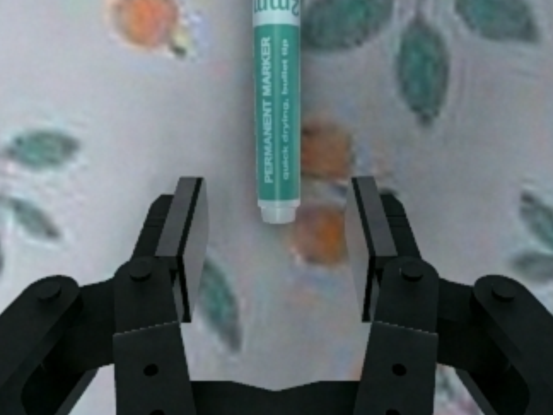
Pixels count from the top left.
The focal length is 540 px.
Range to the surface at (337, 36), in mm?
190 mm.
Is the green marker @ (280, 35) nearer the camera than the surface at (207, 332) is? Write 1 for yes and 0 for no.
1
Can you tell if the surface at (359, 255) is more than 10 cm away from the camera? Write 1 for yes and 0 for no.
1
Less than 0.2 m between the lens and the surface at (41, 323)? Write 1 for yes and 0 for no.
1
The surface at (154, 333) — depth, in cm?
10.0 cm.
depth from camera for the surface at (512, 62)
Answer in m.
0.191 m.
